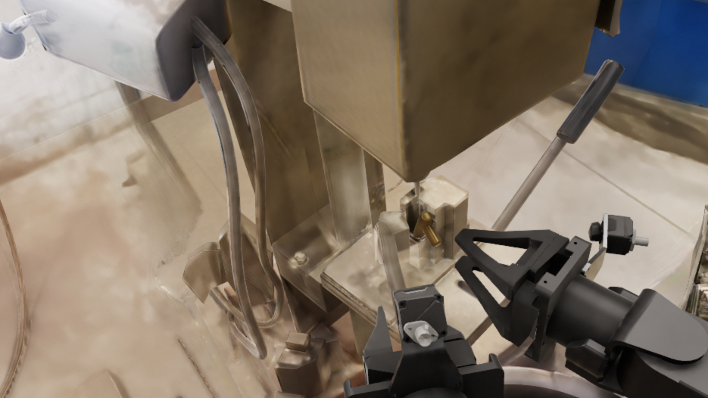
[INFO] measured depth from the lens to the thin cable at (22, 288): 1.24 m
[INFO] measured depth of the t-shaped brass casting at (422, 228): 0.59 m
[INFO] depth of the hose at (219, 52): 0.49 m
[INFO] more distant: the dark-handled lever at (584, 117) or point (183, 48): the dark-handled lever at (584, 117)
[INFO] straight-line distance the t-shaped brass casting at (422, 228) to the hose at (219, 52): 0.24 m
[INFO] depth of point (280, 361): 0.82 m
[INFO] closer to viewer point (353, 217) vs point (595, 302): point (595, 302)
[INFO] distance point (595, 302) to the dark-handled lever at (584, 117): 0.26 m
